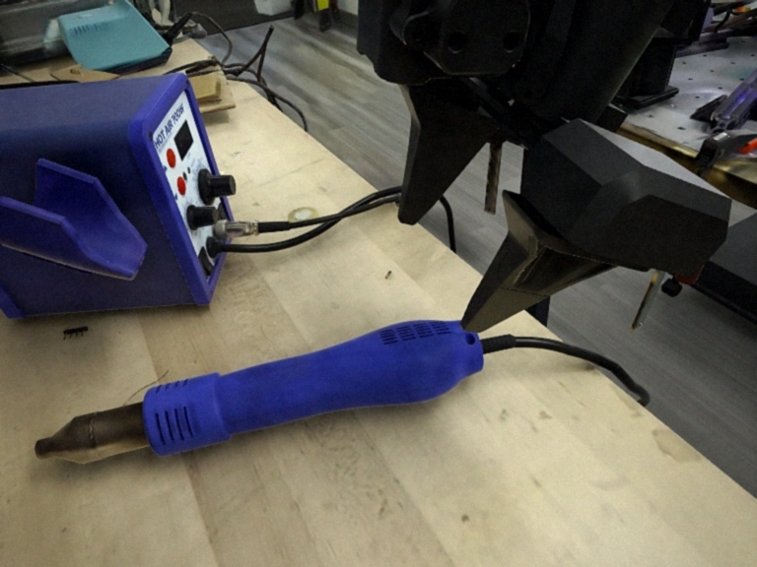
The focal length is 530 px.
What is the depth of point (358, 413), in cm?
30.3
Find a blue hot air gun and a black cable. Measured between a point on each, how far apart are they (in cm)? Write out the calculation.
Blue hot air gun: pixel (240, 407), depth ≈ 27.5 cm
Black cable: pixel (615, 369), depth ≈ 31.6 cm
Difference in the image plane ≈ 21.3 cm
Depth difference = 31.6 − 27.5 = 4.1 cm
Straight-line distance = √(difference in the image plane² + depth difference²) = √(21.3² + 4.1²) = 21.7 cm
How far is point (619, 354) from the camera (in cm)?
151.6
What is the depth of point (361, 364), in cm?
28.1
